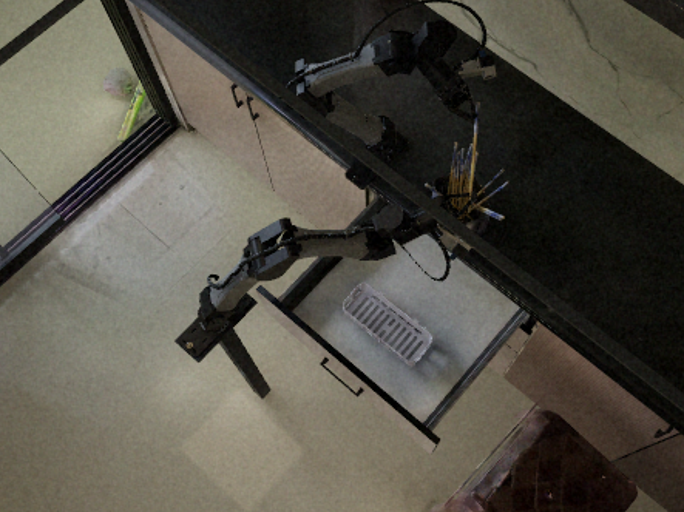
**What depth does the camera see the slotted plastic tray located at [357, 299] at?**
218 centimetres, roughly.

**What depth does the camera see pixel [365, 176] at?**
209 centimetres, roughly.

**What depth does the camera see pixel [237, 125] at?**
266 centimetres, roughly.

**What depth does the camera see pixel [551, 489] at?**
217 centimetres, roughly.

